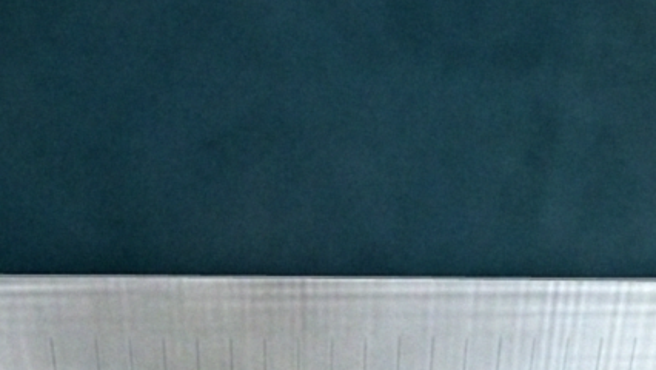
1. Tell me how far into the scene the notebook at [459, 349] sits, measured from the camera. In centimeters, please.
12.4
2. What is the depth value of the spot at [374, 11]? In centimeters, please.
11.4
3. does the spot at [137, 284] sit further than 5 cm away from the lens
yes
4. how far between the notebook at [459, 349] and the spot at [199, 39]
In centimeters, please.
9.1
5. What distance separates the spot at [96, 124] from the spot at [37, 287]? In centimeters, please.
4.0
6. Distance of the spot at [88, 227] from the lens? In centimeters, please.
11.7
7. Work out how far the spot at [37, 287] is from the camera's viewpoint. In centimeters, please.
11.5
